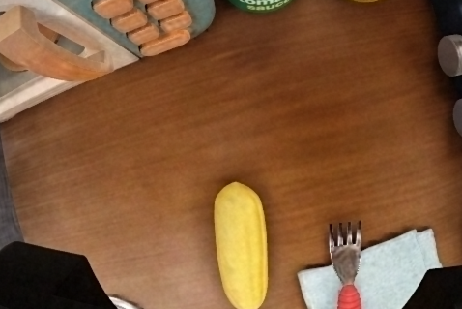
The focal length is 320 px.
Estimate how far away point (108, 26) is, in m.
0.146
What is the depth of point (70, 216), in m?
0.219
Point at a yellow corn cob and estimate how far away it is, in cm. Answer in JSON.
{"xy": [242, 270], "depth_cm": 19.1}
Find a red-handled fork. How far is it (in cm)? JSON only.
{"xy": [345, 267], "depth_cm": 21.4}
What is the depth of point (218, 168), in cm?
21.8
